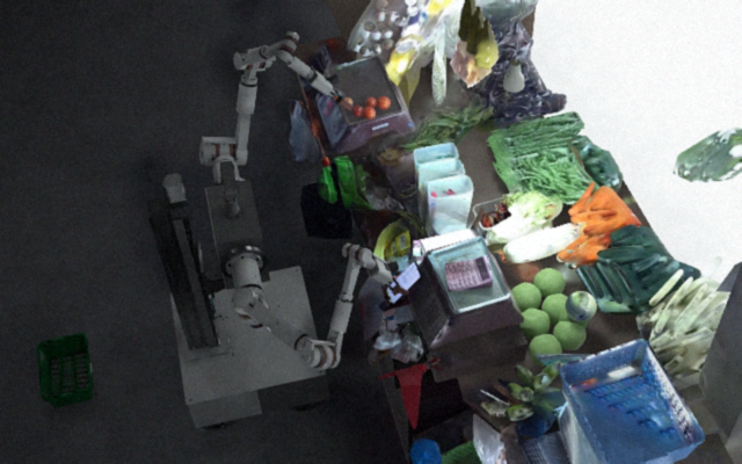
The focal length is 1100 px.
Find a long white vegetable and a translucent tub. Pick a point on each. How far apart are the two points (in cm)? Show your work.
Long white vegetable: pixel (552, 244), depth ≈ 388.2 cm
Translucent tub: pixel (448, 208), depth ≈ 392.5 cm
Difference in the image plane ≈ 38.7 cm
Depth difference = 392.5 − 388.2 = 4.3 cm
Distance = √(difference in the image plane² + depth difference²) = √(38.7² + 4.3²) = 38.9 cm
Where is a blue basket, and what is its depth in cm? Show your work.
Pixel: (626, 400)
Edge pixels: (584, 432), (674, 384)
Span in pixels = √((674 − 584)² + (432 − 384)²) = 102 px
Real span ≈ 29.8 cm
Distance = focal length × real span ÷ span in pixels = 1100 × 29.8 ÷ 102 = 321.4 cm
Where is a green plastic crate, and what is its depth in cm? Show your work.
Pixel: (73, 341)
Edge pixels: (60, 337), (69, 404)
Span in pixels = √((69 − 60)² + (404 − 337)²) = 68 px
Real span ≈ 30.7 cm
Distance = focal length × real span ÷ span in pixels = 1100 × 30.7 ÷ 68 = 496.6 cm
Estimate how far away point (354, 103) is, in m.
4.156
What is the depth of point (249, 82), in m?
4.068
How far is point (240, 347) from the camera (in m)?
4.472
